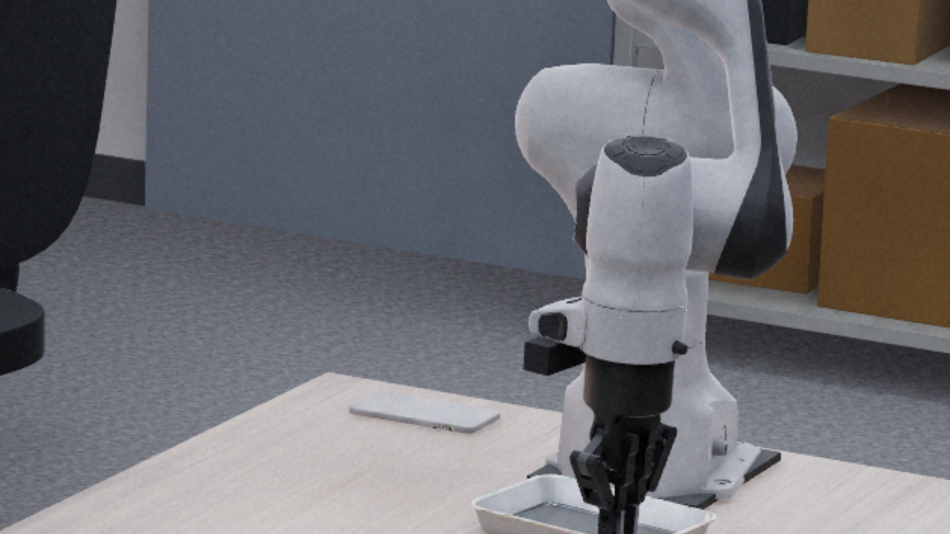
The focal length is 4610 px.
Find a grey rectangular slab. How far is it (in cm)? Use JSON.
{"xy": [402, 411], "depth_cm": 445.5}
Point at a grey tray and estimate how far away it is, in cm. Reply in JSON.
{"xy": [550, 487], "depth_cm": 419.9}
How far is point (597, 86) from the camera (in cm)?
414.9
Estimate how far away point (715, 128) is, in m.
4.116
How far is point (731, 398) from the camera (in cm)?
432.0
